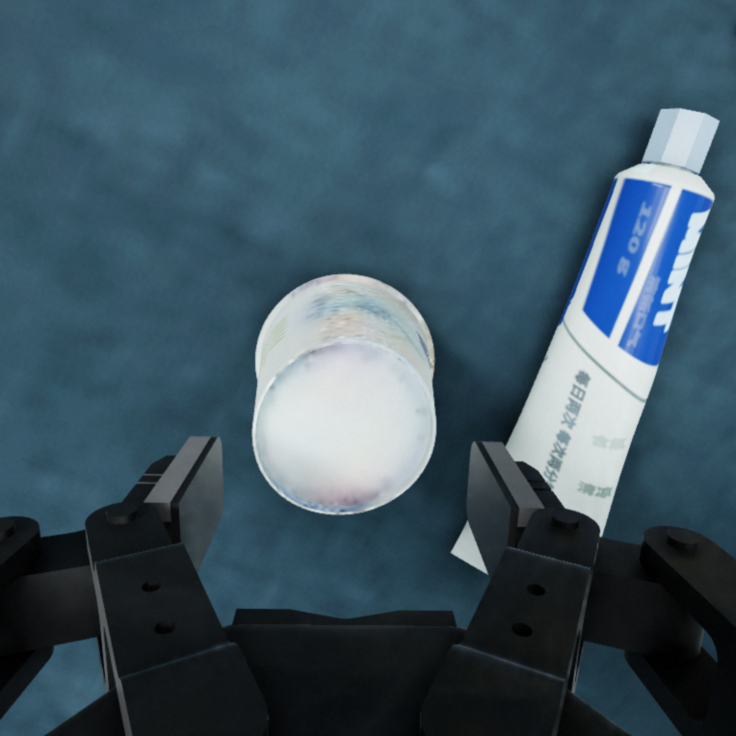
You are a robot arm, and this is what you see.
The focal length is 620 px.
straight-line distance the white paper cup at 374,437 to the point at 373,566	13 centimetres
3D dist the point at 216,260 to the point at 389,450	11 centimetres
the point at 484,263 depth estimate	25 centimetres
